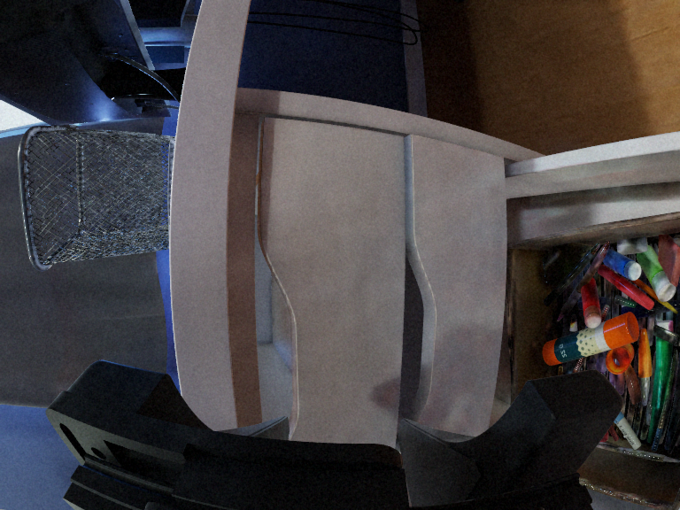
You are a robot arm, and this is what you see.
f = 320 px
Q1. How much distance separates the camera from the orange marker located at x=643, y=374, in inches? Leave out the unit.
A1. 7.2

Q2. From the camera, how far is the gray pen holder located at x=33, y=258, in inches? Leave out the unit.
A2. 5.6

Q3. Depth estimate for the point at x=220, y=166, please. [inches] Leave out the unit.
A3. 6.3

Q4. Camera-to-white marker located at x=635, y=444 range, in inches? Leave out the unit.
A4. 6.7

